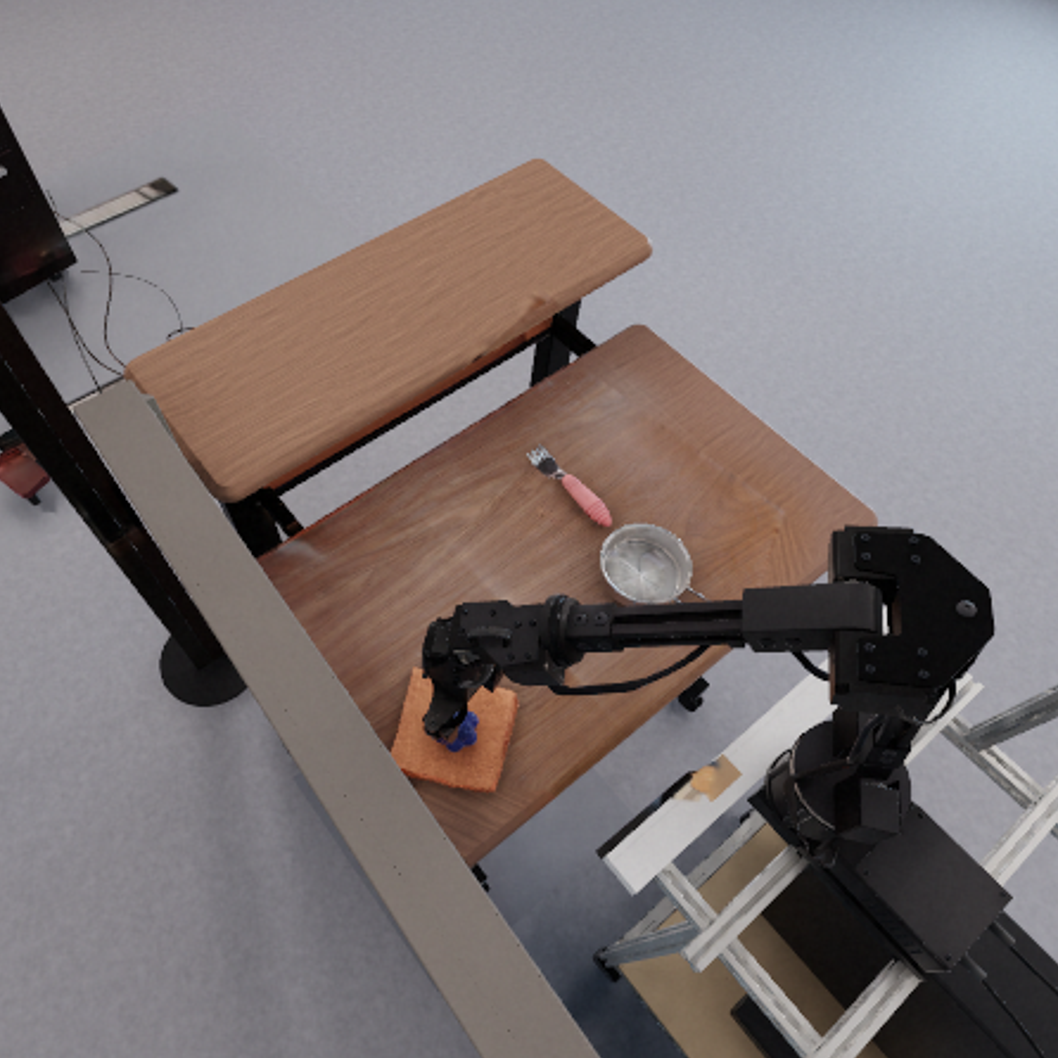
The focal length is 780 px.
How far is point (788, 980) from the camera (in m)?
1.090
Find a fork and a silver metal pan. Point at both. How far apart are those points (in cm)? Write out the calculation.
Fork: at (598, 515), depth ≈ 88.7 cm
Silver metal pan: at (639, 558), depth ≈ 87.3 cm
Difference across the image ≈ 6.5 cm
Depth difference = 88.7 − 87.3 = 1.4 cm
Distance = √(difference across the image² + depth difference²) = √(6.5² + 1.4²) = 6.6 cm
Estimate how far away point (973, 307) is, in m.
1.981
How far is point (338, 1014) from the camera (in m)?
1.192
